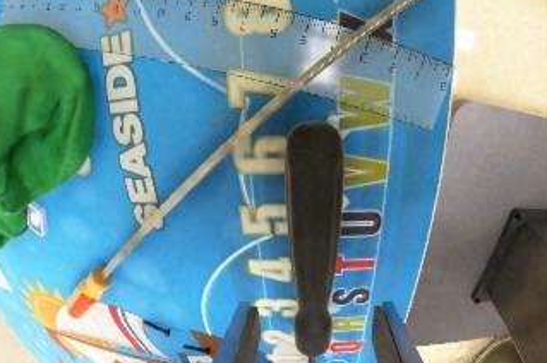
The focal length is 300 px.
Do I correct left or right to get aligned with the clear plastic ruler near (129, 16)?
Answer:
Left
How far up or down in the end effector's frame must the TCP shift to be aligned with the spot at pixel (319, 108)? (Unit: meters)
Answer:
Up by 0.075 meters
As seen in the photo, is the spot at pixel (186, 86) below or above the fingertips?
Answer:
Above
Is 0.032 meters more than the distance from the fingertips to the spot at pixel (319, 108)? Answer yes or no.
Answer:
No
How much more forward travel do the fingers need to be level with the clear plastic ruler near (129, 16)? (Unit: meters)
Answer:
Roughly 0.006 meters
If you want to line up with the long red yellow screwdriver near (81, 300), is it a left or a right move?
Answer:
Left
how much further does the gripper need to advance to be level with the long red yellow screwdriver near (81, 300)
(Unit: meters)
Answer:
Roughly 0.021 meters
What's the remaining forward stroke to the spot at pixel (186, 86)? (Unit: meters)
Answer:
Roughly 0.014 meters
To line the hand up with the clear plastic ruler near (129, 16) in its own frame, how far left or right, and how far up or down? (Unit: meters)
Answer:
Left by 0.066 meters / up by 0.111 meters
